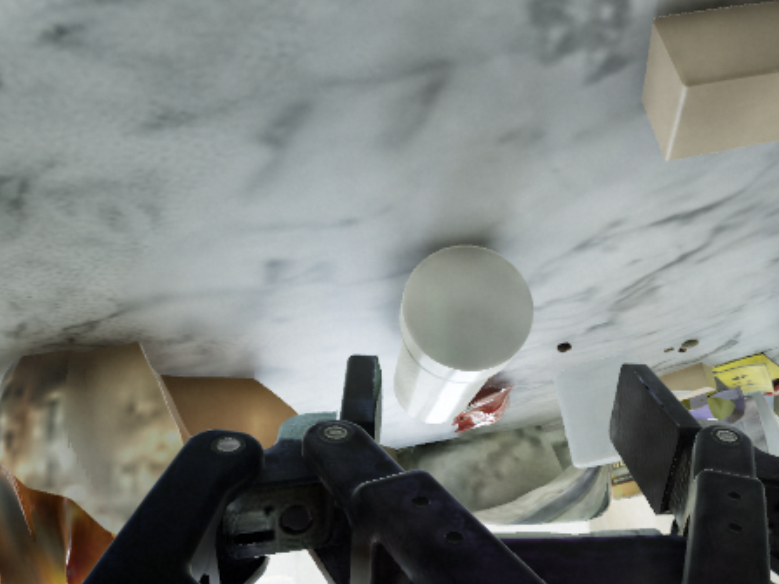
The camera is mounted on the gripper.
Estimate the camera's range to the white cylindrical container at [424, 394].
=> 20.6 centimetres
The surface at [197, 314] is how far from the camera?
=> 19.1 centimetres
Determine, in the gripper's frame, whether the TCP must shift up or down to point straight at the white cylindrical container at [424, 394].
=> down
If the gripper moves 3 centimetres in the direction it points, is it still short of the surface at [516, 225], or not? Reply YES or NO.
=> NO
